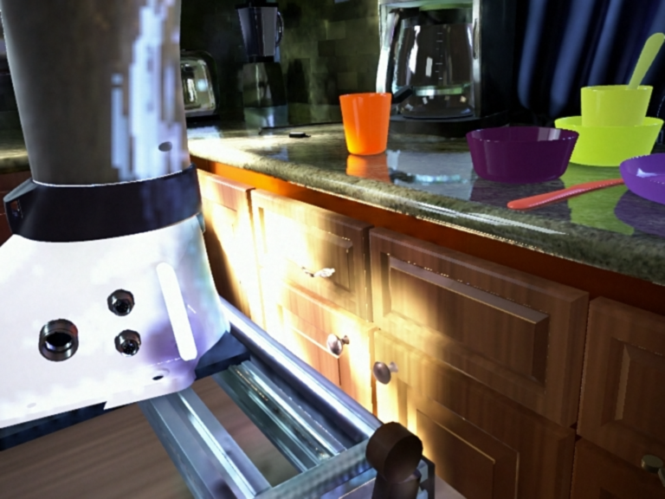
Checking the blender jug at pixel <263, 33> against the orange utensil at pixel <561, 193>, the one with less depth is the orange utensil.
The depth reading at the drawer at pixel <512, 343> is 54.9 centimetres.
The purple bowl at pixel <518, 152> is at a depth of 56.7 centimetres.
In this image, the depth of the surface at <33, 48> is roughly 32.9 centimetres.
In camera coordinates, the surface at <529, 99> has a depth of 107.5 centimetres.
